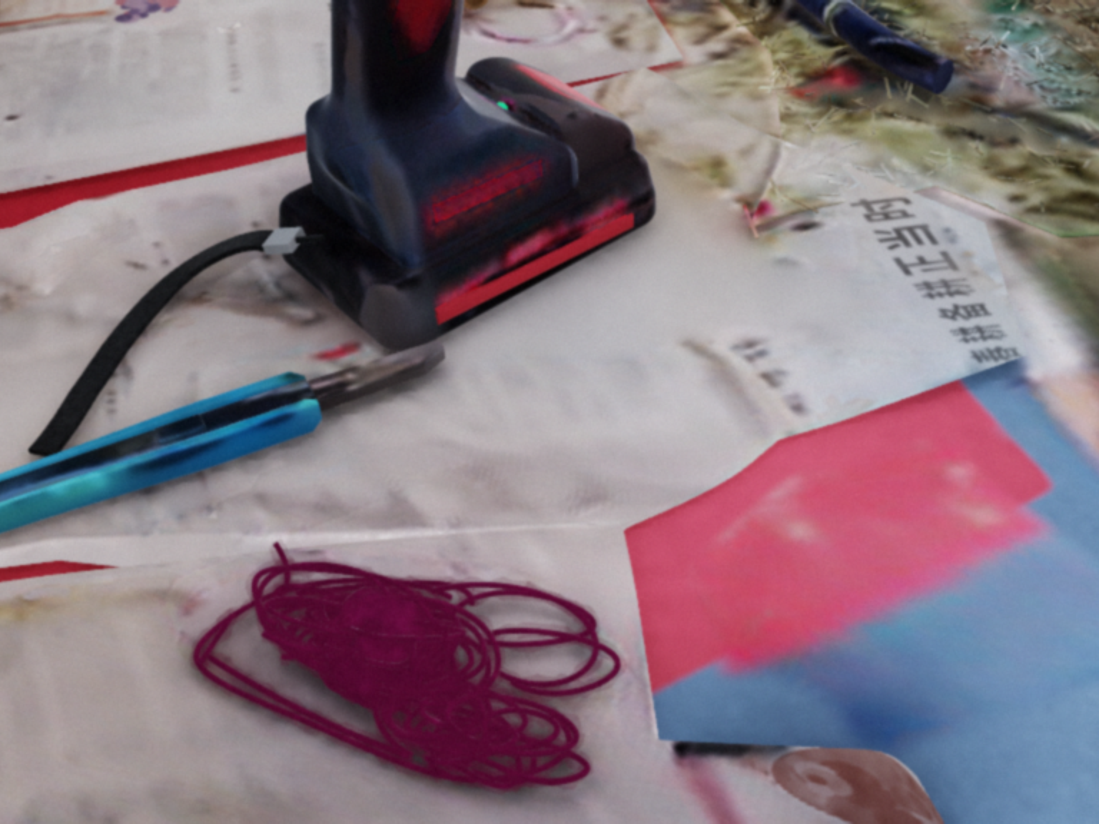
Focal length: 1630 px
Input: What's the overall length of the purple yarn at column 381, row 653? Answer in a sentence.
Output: Judging from the image, the purple yarn at column 381, row 653 is about 0.107 meters long.
